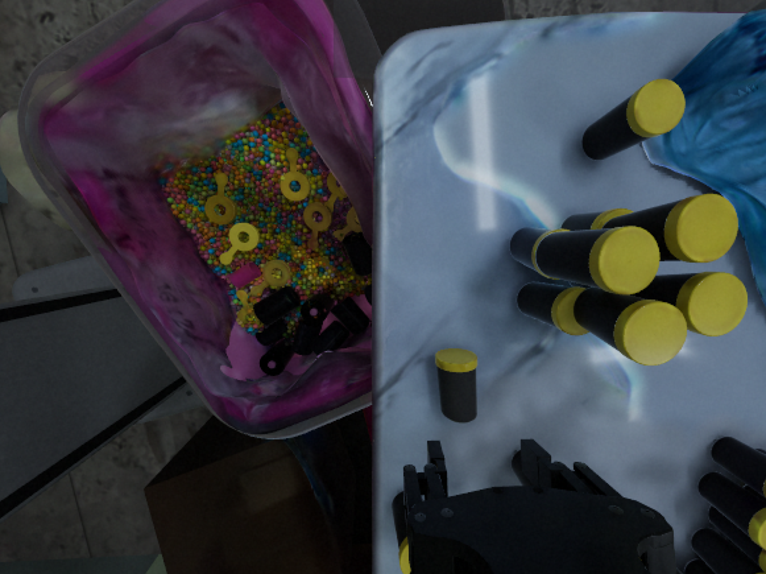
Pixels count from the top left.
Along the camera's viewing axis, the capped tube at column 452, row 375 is 216 millimeters out.
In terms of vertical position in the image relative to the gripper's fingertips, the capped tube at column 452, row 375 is further up.
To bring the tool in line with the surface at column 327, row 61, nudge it left.
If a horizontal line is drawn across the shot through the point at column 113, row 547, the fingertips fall above it.
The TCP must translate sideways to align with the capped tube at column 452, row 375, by 8 millimeters left.
